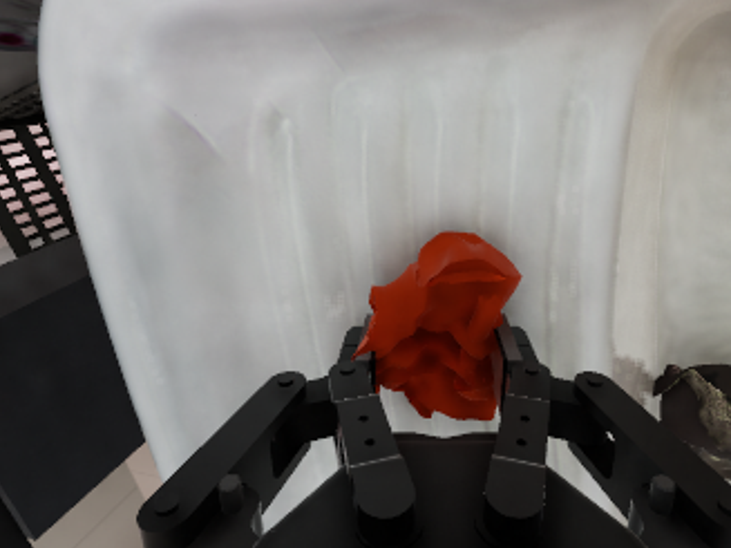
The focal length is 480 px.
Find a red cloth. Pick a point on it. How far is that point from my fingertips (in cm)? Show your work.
Where the fingertips would meet: pixel (435, 342), depth ≈ 19.5 cm
Red cloth: pixel (421, 320), depth ≈ 17.6 cm
Forward = object depth - fingertip depth = 17.6 - 19.5 = -1.9 cm
Right of the fingertips ≈ -0.6 cm
Down from the fingertips ≈ -1.1 cm
Total distance = √(forward² + right² + down²) = √((-1.9)² + (-0.6)² + (-1.1)²) = 2.3 cm
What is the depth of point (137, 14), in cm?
13.0
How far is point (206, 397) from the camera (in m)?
0.198
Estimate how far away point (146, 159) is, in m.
0.163
